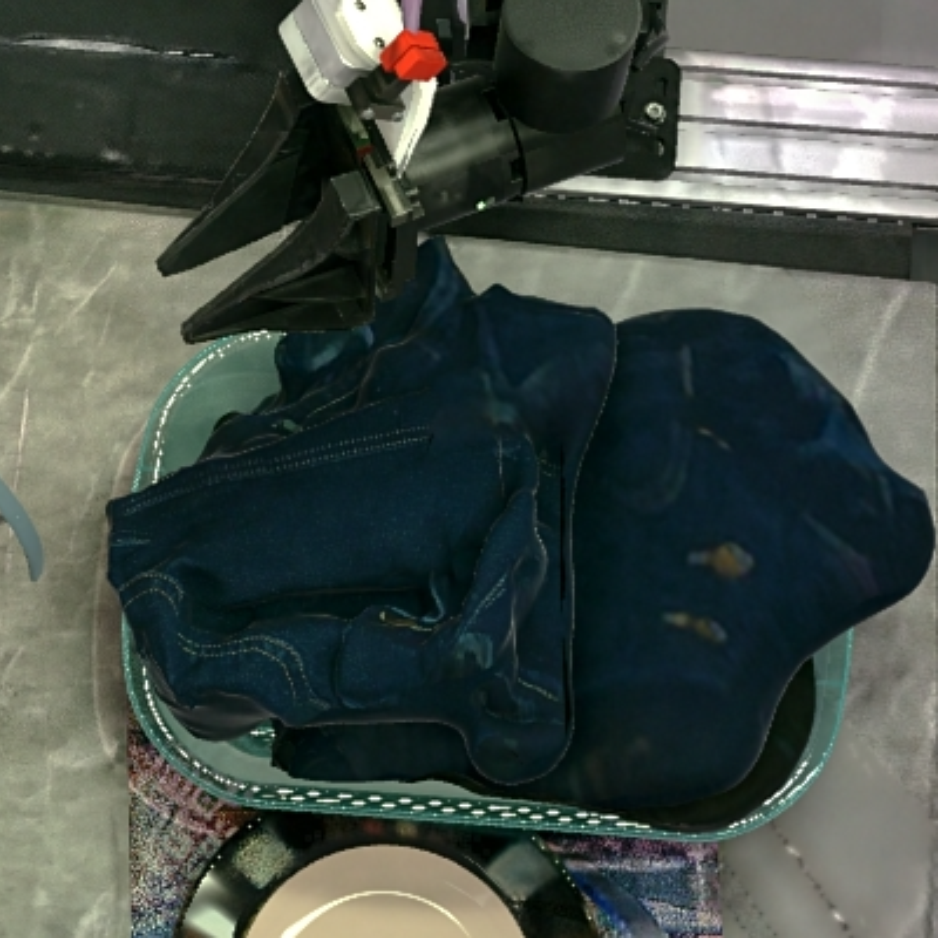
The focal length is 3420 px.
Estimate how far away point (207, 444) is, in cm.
178.1
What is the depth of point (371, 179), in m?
1.46
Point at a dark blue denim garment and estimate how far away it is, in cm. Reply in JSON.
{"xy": [451, 575], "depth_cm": 170.6}
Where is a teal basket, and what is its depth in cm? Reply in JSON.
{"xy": [219, 772], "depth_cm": 173.9}
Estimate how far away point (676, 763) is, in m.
1.70
